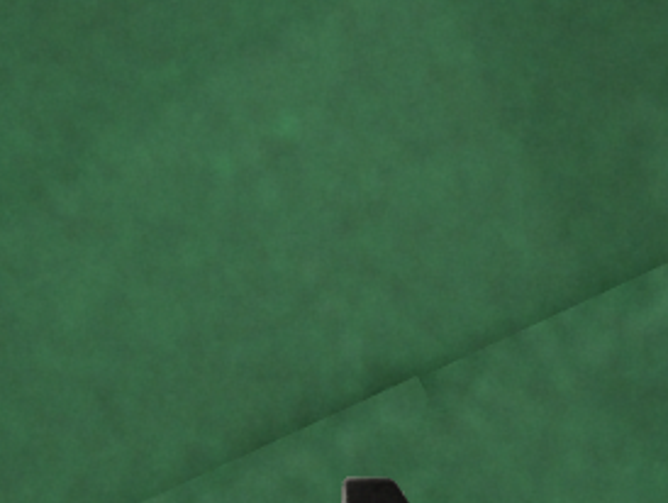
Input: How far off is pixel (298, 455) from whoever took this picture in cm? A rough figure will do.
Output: Approx. 18cm
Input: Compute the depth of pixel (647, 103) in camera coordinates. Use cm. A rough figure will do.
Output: Approx. 18cm
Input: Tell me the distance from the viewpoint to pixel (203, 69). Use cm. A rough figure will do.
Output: Approx. 18cm
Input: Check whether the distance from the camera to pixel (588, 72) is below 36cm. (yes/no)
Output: Yes
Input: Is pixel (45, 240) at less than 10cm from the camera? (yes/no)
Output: No
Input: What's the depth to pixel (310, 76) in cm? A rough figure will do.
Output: Approx. 18cm
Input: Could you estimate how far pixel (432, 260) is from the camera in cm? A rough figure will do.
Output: Approx. 18cm
